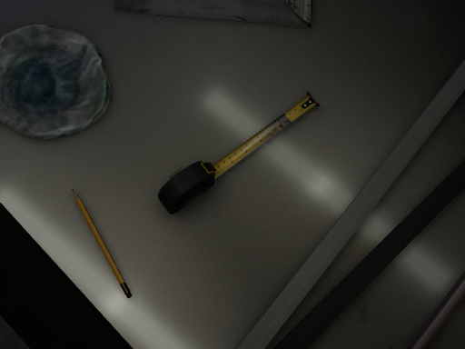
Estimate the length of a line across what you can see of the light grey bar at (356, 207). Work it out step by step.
True size ≈ 2.8 cm
Edges: (350, 203), (366, 216)
Size in the image = √((366 − 350)² + (216 − 203)²) = 21 px
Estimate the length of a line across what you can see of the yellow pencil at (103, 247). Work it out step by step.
True size ≈ 16.2 cm
Edges: (72, 189), (129, 296)
Size in the image = √((129 − 72)² + (296 − 189)²) = 121 px
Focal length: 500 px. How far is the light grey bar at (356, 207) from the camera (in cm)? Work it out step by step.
Distance from the camera = focal length × true size / size in the image = 500 × 2.8 / 21 = 66.7 cm
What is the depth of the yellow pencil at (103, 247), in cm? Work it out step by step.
Distance from the camera = focal length × true size / size in the image = 500 × 16.2 / 121 = 66.9 cm
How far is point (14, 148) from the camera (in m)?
0.678
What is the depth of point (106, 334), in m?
0.621
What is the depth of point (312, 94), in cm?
73.1
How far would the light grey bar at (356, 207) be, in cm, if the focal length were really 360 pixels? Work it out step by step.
Distance from the camera = focal length × true size / size in the image = 360 × 2.8 / 21 = 48.0 cm
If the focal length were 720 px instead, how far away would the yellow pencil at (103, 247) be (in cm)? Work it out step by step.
Distance from the camera = focal length × true size / size in the image = 720 × 16.2 / 121 = 96.4 cm
